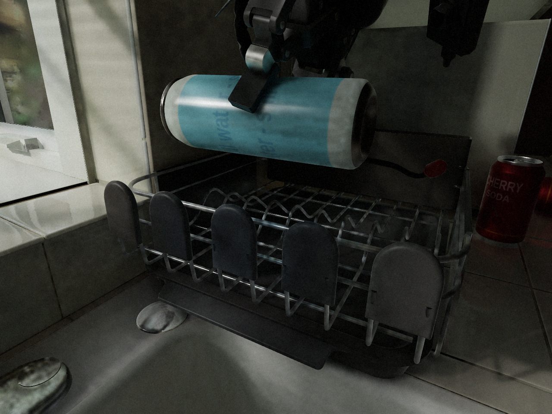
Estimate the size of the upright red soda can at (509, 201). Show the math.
True size: about 13.3 cm
Opposite edges: (499, 242), (521, 156)
Apparent size = sqrt((521 - 499)^2 + (242 - 156)^2) = 89 px
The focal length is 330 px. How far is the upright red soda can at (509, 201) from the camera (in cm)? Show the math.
Depth = focal length * true size / apparent size = 330 * 13.3 / 89 = 49.3 cm
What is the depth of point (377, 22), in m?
0.788
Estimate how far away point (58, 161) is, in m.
0.463
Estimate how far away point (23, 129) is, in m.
0.509
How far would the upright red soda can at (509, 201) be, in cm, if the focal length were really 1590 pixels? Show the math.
Depth = focal length * true size / apparent size = 1590 * 13.3 / 89 = 237.6 cm
